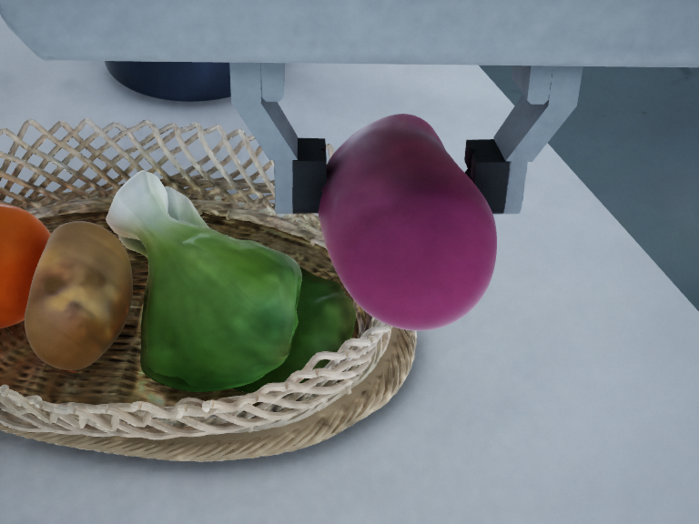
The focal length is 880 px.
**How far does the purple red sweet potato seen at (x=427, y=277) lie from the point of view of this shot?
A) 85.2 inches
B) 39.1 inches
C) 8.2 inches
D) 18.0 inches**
C

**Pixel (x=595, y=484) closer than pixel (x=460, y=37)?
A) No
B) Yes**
A

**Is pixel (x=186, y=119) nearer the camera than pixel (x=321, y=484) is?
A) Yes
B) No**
B

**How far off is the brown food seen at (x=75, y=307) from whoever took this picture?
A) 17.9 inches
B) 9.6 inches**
A

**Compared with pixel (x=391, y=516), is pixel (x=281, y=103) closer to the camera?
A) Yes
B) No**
B

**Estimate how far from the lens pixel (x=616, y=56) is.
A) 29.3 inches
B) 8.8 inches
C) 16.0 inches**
B

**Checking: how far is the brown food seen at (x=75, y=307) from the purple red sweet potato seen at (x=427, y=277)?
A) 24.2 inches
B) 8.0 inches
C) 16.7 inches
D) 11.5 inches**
D

